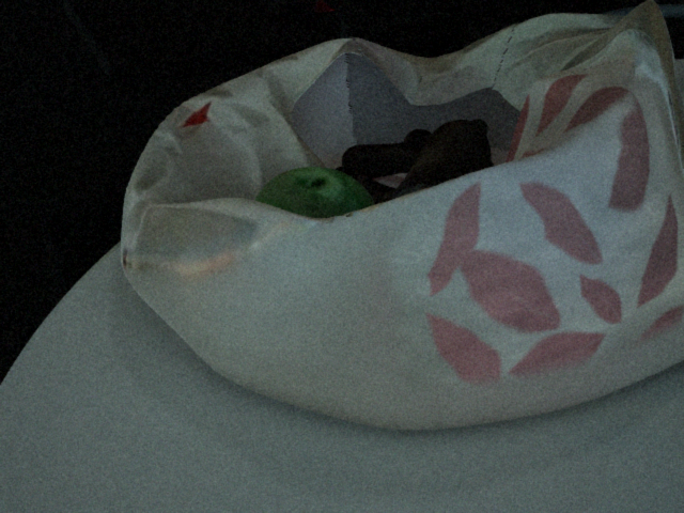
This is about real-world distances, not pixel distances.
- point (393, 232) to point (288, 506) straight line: 5.8 in.
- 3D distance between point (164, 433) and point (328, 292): 5.0 in.
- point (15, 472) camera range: 27.0 in.
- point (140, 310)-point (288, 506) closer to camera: Point (288, 506).
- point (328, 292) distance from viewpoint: 26.0 in.
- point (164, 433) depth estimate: 28.0 in.
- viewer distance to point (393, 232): 25.4 in.
